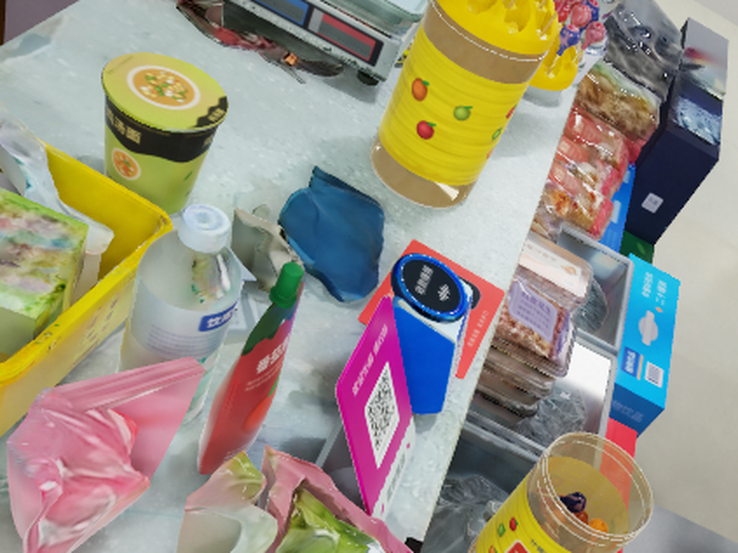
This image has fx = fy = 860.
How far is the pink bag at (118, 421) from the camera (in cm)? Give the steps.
Actual span ≈ 14.1 cm
Endpoints: (12, 509), (193, 359)
Apparent span = √((193 - 12)² + (509 - 359)²) = 235 px
Distance = focal length · actual span / apparent span = 860 · 14.1 / 235 = 51.6 cm
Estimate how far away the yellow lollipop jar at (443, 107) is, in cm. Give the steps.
Actual span ≈ 12.8 cm
Endpoints: (397, 82), (500, 138)
Apparent span = √((500 - 397)² + (138 - 82)²) = 117 px
Distance = focal length · actual span / apparent span = 860 · 12.8 / 117 = 94.1 cm
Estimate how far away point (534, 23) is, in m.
0.858
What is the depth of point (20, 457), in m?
0.503
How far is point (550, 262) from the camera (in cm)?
130.2
